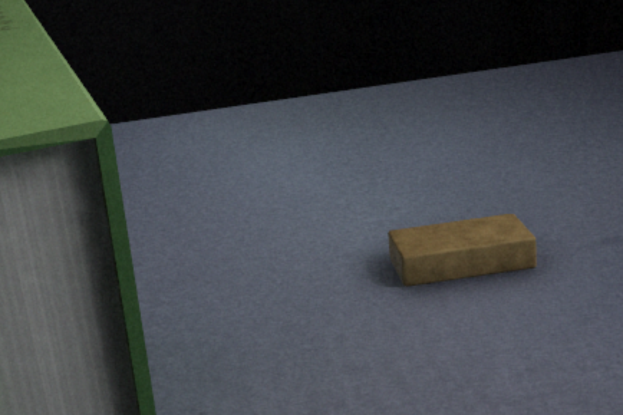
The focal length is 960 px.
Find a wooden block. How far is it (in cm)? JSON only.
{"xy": [419, 253], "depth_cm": 41.7}
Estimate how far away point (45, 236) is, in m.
0.151
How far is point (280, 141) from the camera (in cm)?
63.3
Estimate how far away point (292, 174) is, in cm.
57.2
